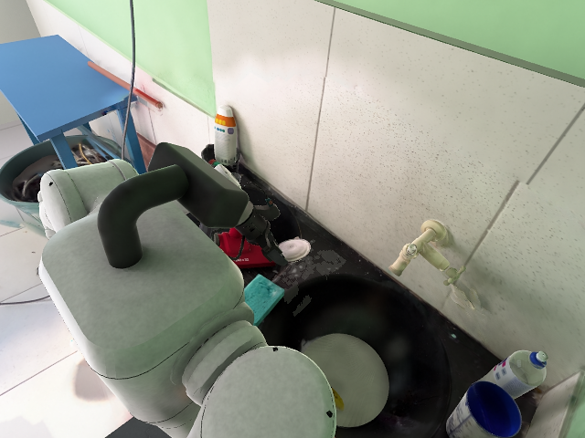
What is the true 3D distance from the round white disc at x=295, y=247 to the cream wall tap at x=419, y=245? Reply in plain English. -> The round white disc at x=295, y=247 and the cream wall tap at x=419, y=245 sit about 32.6 cm from each other.
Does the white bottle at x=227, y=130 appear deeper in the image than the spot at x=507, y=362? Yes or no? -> Yes
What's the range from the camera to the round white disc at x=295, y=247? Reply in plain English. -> Measured from the camera, the round white disc at x=295, y=247 is 93.9 cm away.
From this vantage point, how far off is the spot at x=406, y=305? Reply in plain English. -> The spot at x=406, y=305 has a depth from the camera of 99.1 cm.
